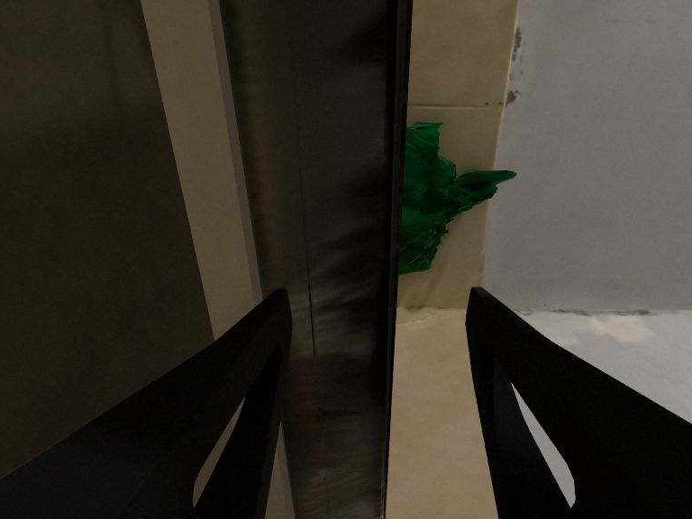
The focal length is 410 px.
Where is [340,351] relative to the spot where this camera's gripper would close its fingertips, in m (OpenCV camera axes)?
(-0.011, 0.021, 0.032)

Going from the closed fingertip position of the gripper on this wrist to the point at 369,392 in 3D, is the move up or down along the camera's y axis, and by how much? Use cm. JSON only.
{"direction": "down", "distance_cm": 3.8}

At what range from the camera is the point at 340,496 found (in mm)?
192

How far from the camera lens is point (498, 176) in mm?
586

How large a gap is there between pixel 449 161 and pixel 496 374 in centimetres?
52.4

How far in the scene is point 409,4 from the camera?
0.256ft

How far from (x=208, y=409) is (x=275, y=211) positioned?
70 mm

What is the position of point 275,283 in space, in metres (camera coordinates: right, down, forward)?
(-0.023, 0.008, 0.137)

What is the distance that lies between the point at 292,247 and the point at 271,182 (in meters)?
0.021

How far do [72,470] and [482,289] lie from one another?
0.090 meters

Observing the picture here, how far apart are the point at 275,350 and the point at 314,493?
0.119m

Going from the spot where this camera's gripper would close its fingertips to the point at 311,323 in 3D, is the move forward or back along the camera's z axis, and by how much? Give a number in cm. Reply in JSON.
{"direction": "forward", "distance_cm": 2.7}

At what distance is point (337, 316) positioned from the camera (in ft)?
0.467

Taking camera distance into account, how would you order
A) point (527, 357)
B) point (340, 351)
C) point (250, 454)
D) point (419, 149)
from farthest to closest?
point (419, 149) > point (340, 351) > point (250, 454) > point (527, 357)

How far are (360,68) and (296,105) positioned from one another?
0.063ft

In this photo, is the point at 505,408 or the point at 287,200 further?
the point at 287,200

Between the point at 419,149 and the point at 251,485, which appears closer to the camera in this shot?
the point at 251,485

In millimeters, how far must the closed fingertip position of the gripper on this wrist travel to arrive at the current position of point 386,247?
20

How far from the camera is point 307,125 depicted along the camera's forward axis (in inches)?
4.42

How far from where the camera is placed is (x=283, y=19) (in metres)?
0.101

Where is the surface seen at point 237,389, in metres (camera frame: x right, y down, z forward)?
(-0.020, 0.024, 0.078)

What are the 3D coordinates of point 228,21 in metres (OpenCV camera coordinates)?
(-0.028, -0.058, 0.102)

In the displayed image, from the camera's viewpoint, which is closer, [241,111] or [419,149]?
[241,111]

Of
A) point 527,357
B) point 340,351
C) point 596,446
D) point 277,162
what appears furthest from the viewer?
point 340,351

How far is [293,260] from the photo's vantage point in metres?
0.133

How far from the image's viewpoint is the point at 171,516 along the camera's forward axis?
5.6 cm

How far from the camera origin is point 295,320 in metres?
0.144
